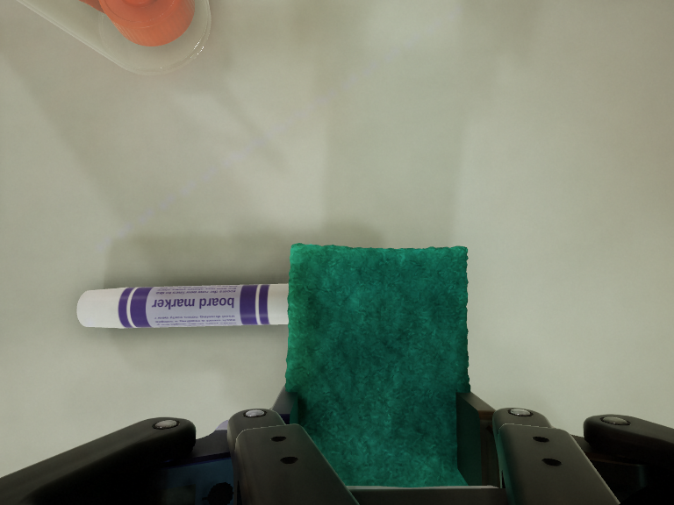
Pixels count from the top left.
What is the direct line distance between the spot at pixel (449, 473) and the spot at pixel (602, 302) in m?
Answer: Somewhere around 0.122 metres.
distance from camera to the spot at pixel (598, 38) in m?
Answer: That's 0.198 metres.
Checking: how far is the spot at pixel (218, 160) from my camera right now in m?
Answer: 0.191 metres, roughly.
